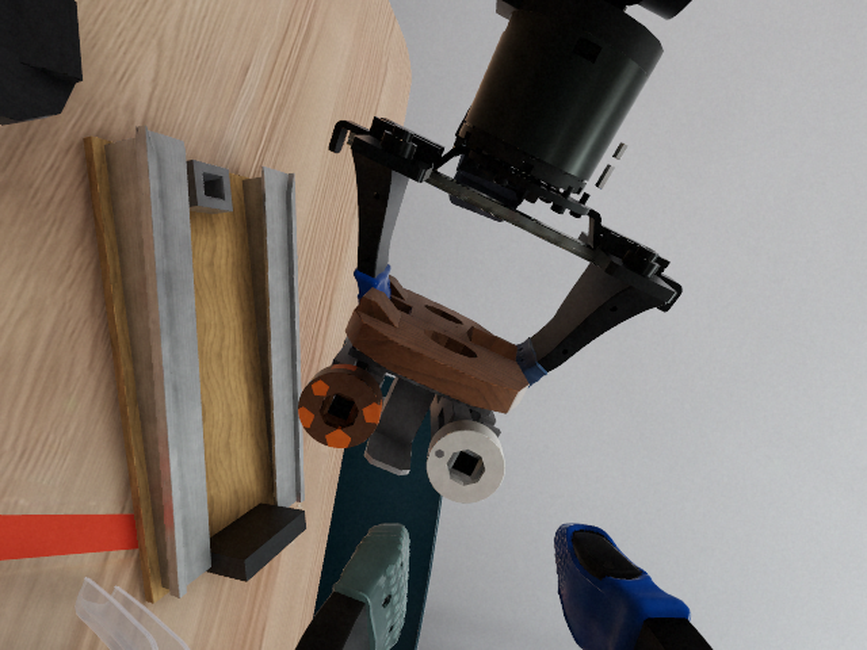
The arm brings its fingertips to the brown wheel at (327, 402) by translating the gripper 5.6 cm left, 0.2 cm up and 6.0 cm forward.
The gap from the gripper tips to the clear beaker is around 19.6 cm.
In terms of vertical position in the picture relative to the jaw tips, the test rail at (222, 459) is further up.
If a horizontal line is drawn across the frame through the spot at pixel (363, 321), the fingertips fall below it.
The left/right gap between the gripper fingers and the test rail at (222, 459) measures 16.2 cm left.
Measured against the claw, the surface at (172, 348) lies left.
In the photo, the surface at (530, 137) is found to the right of the gripper.
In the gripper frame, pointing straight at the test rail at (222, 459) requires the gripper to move down.
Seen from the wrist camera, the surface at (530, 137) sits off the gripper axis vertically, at 10.0 cm up.
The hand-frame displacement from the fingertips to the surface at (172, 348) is 16.0 cm left, 1.1 cm down and 12.9 cm forward.
